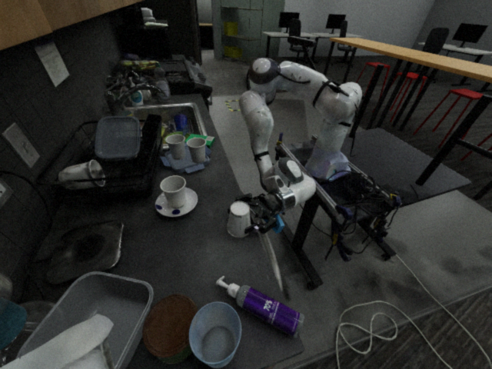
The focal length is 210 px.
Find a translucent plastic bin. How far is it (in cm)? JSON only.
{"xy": [137, 296], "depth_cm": 46.9}
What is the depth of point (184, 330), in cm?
39.4
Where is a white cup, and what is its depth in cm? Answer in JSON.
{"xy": [241, 217], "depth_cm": 58.8}
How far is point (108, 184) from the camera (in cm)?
76.9
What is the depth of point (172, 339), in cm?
38.3
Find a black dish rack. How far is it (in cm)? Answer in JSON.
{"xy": [120, 177], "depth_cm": 63.9}
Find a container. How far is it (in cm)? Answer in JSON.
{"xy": [118, 147], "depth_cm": 80.6}
